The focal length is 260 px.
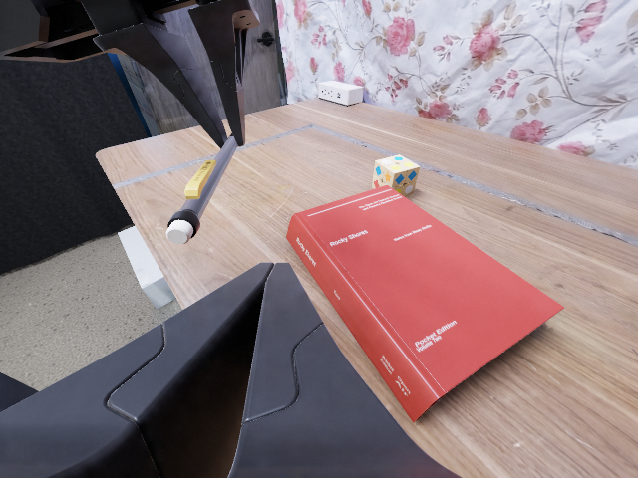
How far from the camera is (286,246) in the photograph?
34.0 cm

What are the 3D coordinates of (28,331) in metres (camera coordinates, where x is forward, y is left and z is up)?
(1.198, 1.338, -0.425)

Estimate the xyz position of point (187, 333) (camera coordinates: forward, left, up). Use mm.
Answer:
(40, 20, -14)

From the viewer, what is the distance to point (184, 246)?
343 millimetres

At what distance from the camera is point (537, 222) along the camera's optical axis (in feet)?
1.205

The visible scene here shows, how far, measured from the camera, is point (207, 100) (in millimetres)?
174

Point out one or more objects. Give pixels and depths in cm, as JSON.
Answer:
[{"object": "red book", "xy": [416, 316], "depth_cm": 21.7}, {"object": "mechanical pencil", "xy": [187, 222], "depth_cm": 9.4}, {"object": "white socket box", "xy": [335, 94], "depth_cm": 83.1}]

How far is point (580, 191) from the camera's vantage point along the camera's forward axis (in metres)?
0.426

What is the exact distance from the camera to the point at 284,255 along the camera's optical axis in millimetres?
327

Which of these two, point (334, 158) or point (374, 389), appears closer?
point (374, 389)

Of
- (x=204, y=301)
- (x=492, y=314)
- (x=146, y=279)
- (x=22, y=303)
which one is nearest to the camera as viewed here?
(x=204, y=301)

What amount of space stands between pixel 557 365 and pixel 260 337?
0.295 m

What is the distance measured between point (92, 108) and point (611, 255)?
1984mm

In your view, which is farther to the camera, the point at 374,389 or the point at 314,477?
the point at 374,389

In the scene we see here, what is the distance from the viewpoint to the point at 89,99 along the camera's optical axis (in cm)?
133.0

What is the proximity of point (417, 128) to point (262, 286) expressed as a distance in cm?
71.4

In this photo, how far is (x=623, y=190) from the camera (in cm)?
42.5

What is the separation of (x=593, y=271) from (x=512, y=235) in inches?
3.37
